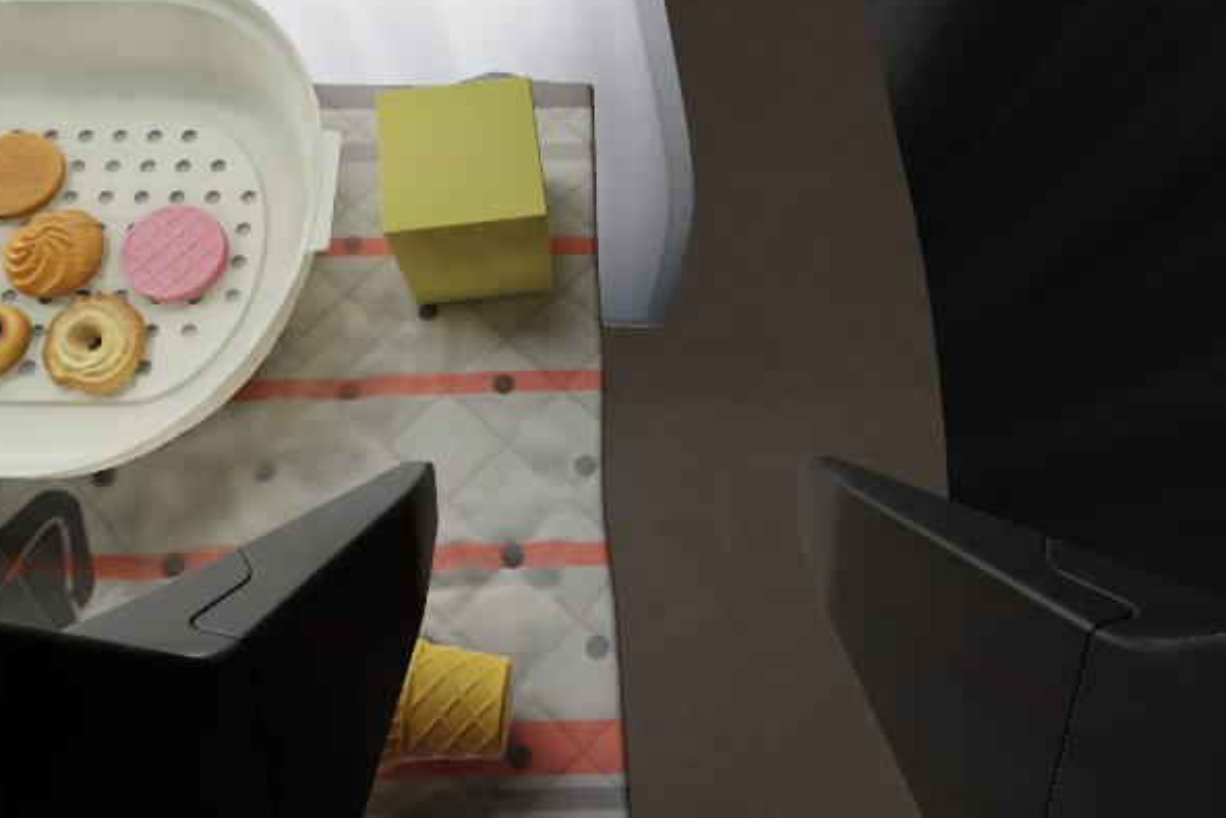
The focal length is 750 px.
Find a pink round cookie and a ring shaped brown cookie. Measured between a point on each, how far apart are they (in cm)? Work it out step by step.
Pink round cookie: at (170, 274), depth ≈ 31.6 cm
Ring shaped brown cookie: at (79, 348), depth ≈ 30.8 cm
Gap across the image ≈ 4.6 cm
Depth gap = 31.6 - 30.8 = 0.8 cm
Straight-line distance = sqrt(gap across the image^2 + depth gap^2) = sqrt(4.6^2 + 0.8^2) = 4.7 cm
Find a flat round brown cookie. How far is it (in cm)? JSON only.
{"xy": [17, 183], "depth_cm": 33.2}
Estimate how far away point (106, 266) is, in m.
0.33
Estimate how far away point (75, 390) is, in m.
0.31
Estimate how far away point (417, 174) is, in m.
0.27
